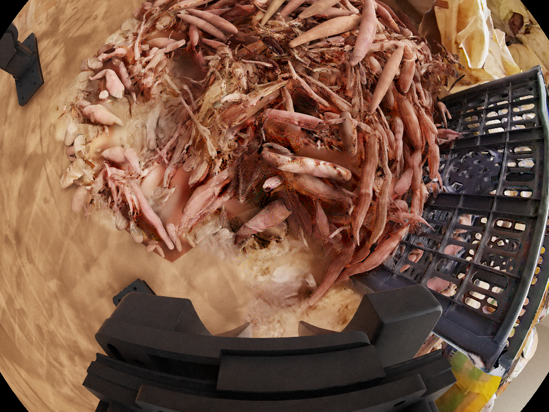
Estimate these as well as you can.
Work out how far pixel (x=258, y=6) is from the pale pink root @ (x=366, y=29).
0.142 meters.
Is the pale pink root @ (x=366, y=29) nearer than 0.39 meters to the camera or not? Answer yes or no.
Yes.
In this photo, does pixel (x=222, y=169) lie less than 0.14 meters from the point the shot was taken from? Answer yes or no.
No.
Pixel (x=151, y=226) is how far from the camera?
0.284 meters.
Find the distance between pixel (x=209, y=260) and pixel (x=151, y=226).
0.100 meters.
